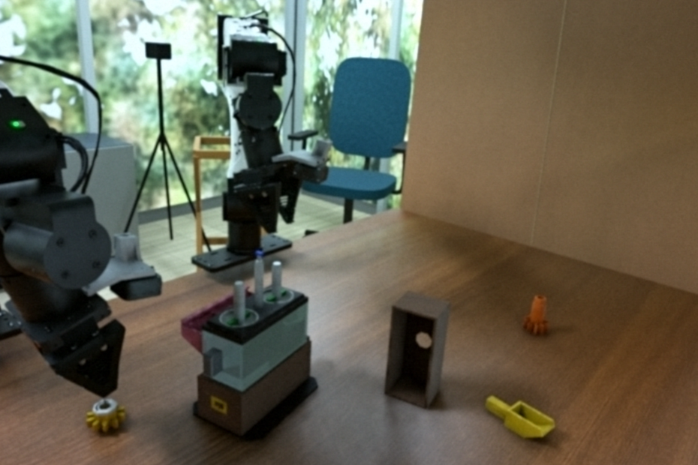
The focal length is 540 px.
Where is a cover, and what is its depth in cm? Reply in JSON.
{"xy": [410, 382], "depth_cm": 70.2}
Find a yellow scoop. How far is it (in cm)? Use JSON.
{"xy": [533, 425], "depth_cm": 60.6}
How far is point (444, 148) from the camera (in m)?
1.355
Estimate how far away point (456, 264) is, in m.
1.112
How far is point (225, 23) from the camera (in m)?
0.936
